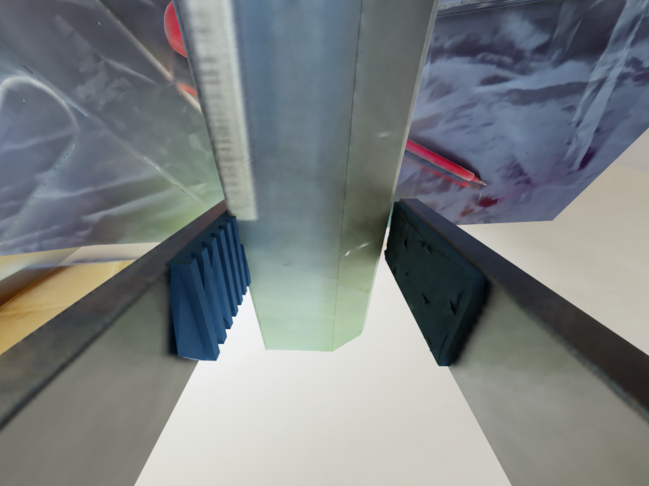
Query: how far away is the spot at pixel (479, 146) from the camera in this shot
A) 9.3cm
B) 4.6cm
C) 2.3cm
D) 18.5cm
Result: D
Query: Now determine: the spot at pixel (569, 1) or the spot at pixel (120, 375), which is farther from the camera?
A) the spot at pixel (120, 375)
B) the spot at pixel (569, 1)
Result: B
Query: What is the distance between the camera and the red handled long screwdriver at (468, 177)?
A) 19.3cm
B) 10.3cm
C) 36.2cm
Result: A
